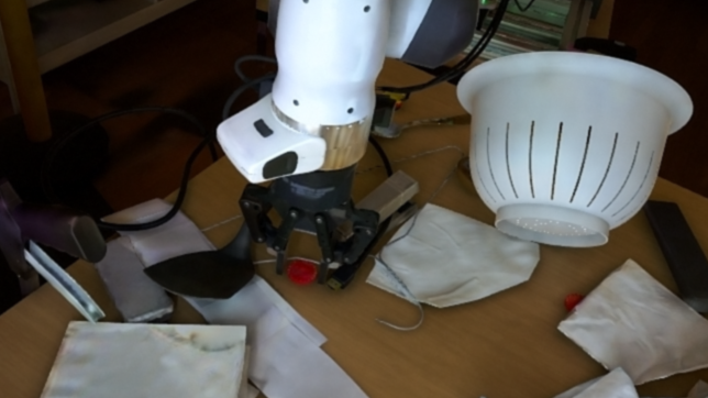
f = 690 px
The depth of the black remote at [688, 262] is 81.1 centimetres.
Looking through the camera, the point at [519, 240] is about 82.8 centimetres away.
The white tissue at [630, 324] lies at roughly 74.0 centimetres from the camera.
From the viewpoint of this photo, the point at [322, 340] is 68.3 centimetres away.
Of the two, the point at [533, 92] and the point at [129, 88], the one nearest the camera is the point at [533, 92].
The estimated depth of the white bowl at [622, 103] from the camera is 69.5 centimetres.
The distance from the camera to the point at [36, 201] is 179.6 centimetres.
